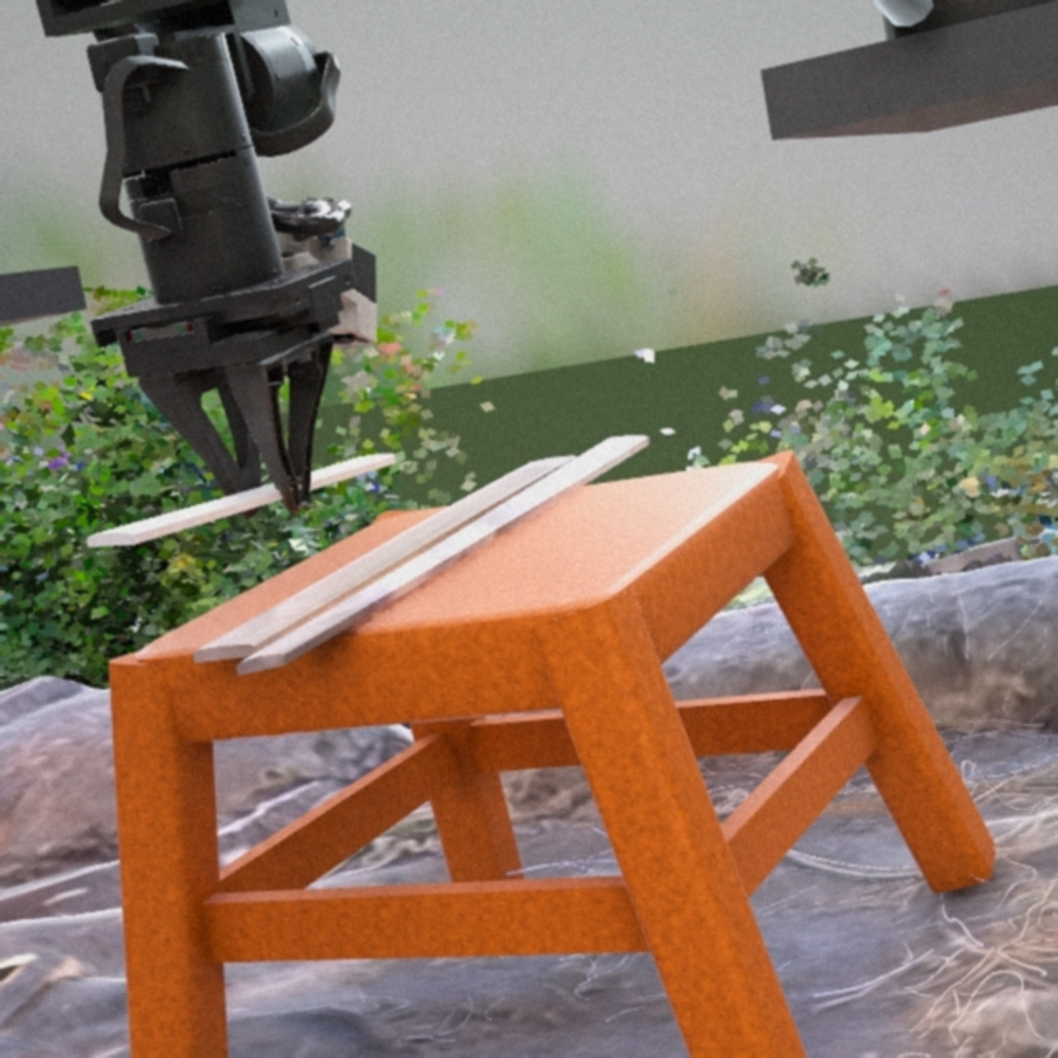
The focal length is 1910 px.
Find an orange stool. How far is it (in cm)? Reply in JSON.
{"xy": [462, 653], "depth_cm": 69.3}
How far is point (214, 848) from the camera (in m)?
0.783
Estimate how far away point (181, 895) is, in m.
0.765
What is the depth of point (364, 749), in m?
1.363
